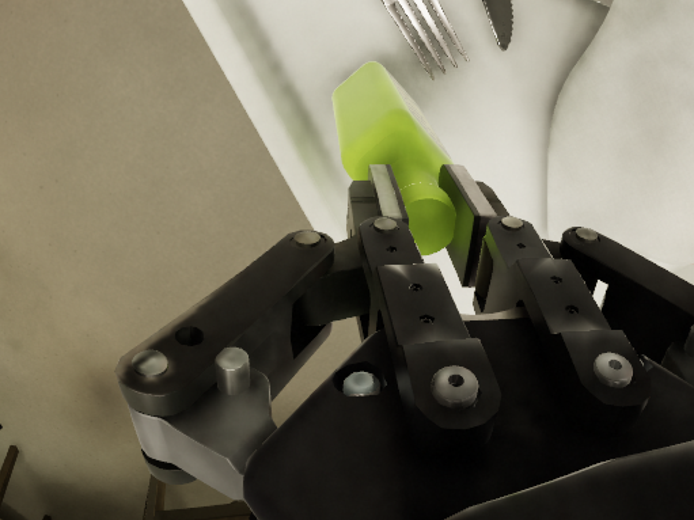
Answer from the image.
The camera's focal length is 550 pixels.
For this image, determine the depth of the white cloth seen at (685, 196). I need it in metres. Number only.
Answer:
0.237
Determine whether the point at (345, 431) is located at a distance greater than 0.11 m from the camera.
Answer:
No
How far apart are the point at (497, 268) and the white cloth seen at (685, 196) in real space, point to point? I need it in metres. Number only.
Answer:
0.182
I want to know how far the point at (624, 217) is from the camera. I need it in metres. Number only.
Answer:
0.264
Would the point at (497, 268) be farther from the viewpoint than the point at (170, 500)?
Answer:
No
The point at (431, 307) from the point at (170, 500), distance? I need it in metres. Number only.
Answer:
1.807
